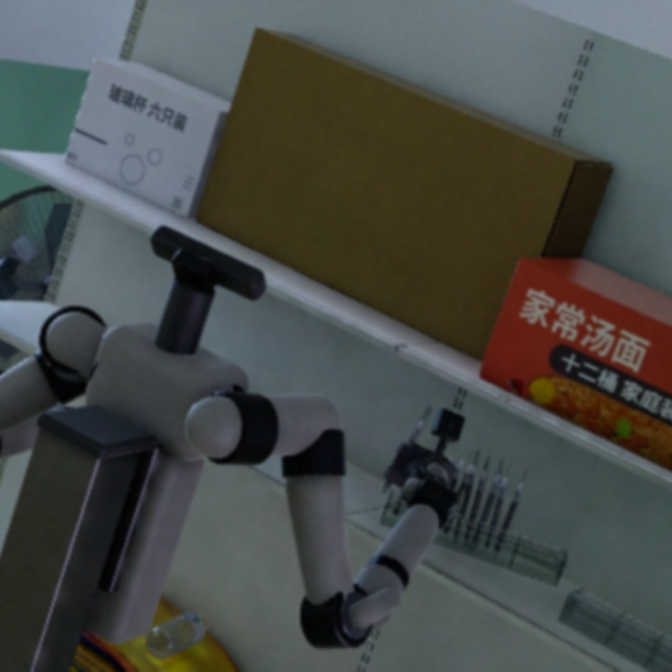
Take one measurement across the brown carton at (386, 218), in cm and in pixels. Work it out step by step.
Actual size ≈ 37.2 cm
Opposite edges: (354, 299), (438, 93)
Apparent size = sqrt((438 - 354)^2 + (299 - 93)^2) = 222 px
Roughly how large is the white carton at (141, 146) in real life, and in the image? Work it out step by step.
Actual size ≈ 23.9 cm
Opposite edges: (127, 192), (165, 74)
Apparent size = sqrt((165 - 127)^2 + (192 - 74)^2) = 124 px
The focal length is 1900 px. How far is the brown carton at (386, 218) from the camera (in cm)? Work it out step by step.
Distance = focal length * actual size / apparent size = 1900 * 37.2 / 222 = 318.4 cm
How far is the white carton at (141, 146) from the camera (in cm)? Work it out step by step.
Distance = focal length * actual size / apparent size = 1900 * 23.9 / 124 = 366.2 cm
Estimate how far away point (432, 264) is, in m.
3.11
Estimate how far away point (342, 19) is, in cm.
334.8
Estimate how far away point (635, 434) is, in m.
2.81
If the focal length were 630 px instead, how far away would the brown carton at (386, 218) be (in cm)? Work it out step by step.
Distance = focal length * actual size / apparent size = 630 * 37.2 / 222 = 105.6 cm
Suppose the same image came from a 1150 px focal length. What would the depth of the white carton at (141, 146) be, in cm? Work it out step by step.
Distance = focal length * actual size / apparent size = 1150 * 23.9 / 124 = 221.7 cm
